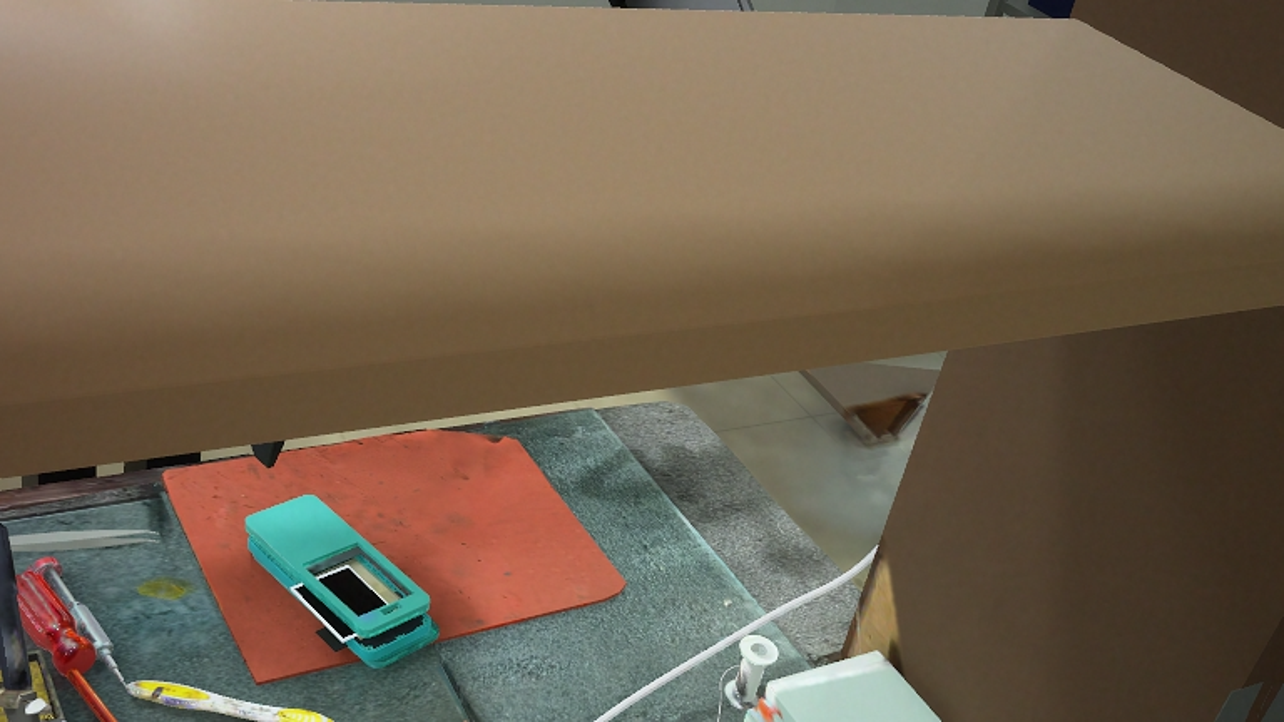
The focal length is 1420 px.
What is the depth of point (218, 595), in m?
0.841
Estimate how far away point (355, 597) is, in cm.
83.6
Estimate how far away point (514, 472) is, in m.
1.002
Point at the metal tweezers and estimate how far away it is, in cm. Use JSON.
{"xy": [69, 542], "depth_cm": 85.6}
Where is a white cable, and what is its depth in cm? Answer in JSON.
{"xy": [768, 617], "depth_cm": 86.0}
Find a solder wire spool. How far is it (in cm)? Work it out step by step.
Location: (739, 696)
Opposite edges: (735, 706), (763, 637)
Apparent span = sqrt((763 - 735)^2 + (706 - 637)^2) = 74 px
Real span ≈ 4.6 cm
Distance from the camera = focal length * real span / apparent span = 1420 * 4.6 / 74 = 88.3 cm
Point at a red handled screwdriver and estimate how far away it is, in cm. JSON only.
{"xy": [34, 614], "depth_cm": 77.7}
